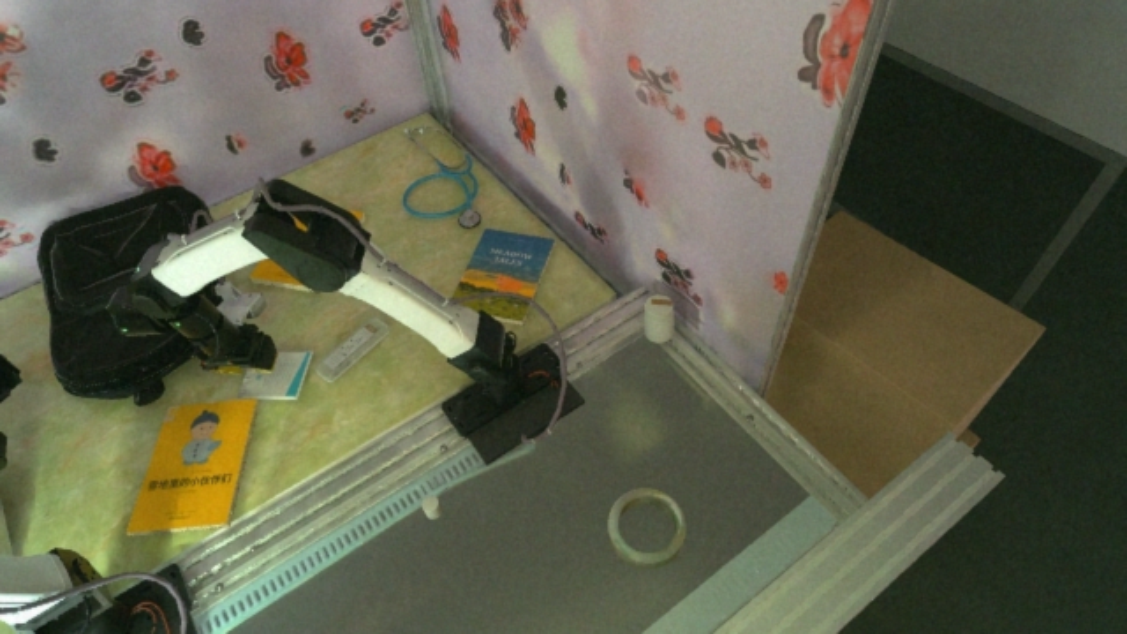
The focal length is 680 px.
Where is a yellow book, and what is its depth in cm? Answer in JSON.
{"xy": [180, 467], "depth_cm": 102.6}
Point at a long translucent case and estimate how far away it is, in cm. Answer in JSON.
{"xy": [324, 368], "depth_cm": 112.1}
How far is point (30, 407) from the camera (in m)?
1.128
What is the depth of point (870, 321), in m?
1.156
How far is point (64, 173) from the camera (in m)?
1.248
